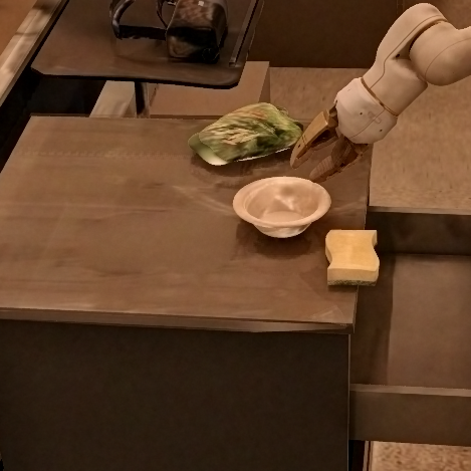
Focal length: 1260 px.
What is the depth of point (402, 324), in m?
2.145
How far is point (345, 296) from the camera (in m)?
1.808
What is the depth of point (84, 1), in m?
2.823
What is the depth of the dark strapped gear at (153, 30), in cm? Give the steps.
Actual span ≈ 22.4 cm
Opposite edges: (113, 30), (223, 30)
Apparent span = 223 - 113 = 110 px
Depth = focal length × actual span / apparent span = 1260 × 22.4 / 110 = 256.6 cm
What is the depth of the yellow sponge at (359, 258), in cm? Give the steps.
Actual span ≈ 8.2 cm
Opposite edges: (325, 258), (378, 258)
Apparent span = 378 - 325 = 53 px
Depth = focal length × actual span / apparent span = 1260 × 8.2 / 53 = 194.9 cm
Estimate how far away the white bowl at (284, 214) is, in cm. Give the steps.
Actual span ≈ 14.7 cm
Opposite edges: (232, 207), (329, 207)
Apparent span = 329 - 232 = 97 px
Depth = focal length × actual span / apparent span = 1260 × 14.7 / 97 = 190.9 cm
